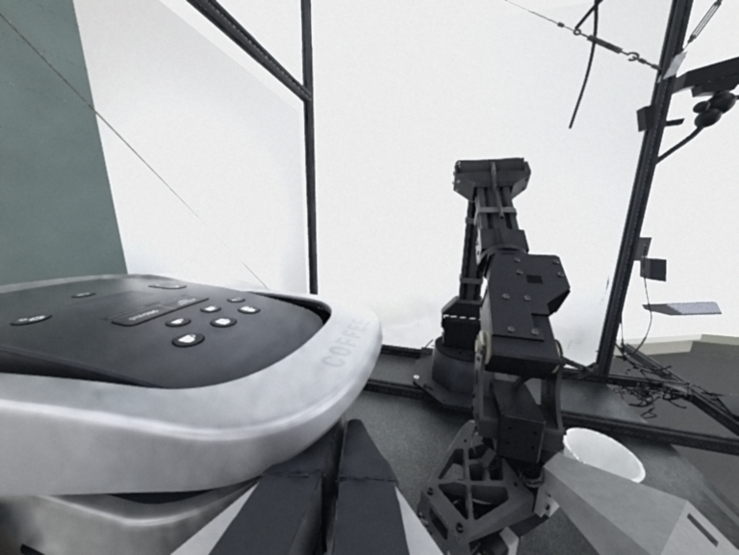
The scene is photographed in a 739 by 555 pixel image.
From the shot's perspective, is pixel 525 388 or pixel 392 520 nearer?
pixel 392 520

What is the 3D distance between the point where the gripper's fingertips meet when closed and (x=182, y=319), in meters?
0.07

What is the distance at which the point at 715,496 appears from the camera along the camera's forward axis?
0.35m

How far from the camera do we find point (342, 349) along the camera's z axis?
0.09 m

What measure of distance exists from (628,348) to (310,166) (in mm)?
999

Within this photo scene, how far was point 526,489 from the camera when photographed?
19.3cm

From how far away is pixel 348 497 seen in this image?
0.05m

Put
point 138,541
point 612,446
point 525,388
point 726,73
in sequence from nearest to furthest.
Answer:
point 138,541, point 525,388, point 612,446, point 726,73

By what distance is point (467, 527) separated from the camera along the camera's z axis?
7.13 inches

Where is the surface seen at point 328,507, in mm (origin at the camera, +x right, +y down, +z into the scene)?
(-10, 54, 61)

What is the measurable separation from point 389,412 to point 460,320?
23.4 cm

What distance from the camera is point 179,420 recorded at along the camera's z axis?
0.182 feet

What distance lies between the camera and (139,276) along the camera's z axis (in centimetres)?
19.2

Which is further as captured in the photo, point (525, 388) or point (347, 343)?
point (525, 388)

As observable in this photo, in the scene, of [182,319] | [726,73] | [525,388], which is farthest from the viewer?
[726,73]

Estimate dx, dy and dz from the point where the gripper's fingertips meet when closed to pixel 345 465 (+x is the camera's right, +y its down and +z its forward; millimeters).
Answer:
(3, -5, -26)

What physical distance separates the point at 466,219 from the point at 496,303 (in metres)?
0.30

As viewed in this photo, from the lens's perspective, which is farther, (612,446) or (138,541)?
(612,446)

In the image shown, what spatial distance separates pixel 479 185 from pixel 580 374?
254 millimetres

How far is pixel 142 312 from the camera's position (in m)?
0.10

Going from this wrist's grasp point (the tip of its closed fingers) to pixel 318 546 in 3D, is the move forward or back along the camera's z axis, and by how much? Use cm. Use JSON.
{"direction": "back", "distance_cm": 2.9}

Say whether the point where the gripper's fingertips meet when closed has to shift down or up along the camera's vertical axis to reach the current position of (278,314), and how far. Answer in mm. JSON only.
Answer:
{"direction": "up", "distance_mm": 30}

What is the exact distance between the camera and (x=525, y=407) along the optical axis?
0.627 ft

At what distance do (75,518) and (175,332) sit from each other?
2.02 inches

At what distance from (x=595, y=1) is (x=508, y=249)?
0.59m

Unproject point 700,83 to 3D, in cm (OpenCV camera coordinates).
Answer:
(57.8, -33.8, 44.9)

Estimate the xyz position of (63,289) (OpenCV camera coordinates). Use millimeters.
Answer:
(-159, 6, 134)
